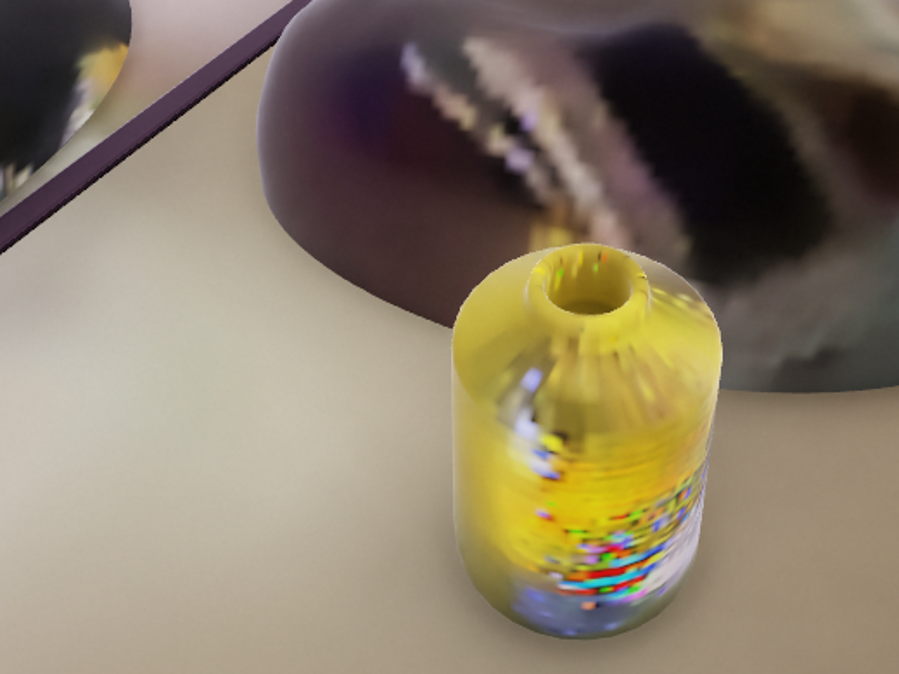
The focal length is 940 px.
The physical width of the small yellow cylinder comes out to 6.3 cm.
